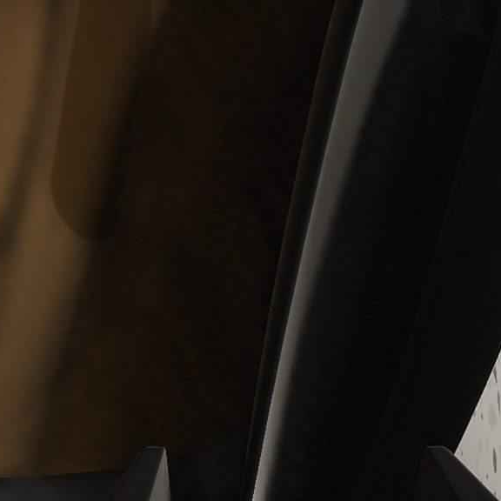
Operator: Next target the spot at pixel (77, 214): what gripper-frame move gets the fingertips there?
A) right 0.03 m; down 0.03 m; forward 0.02 m
B) left 0.03 m; down 0.03 m; forward 0.02 m
C) right 0.03 m; up 0.03 m; forward 0.02 m
D) left 0.03 m; up 0.03 m; forward 0.02 m
Robot: D)
Operator: fingers to the spot at pixel (384, 468) how far
A) 0.05 m
B) 0.03 m
Robot: A)
Operator: What side-to-side motion aligns the claw with the spot at pixel (230, 104) in m? Roughly is fine.
Robot: left 0.01 m
Operator: gripper cam: up or down to line up with the spot at pixel (230, 104)?
A) down
B) up
Robot: B)
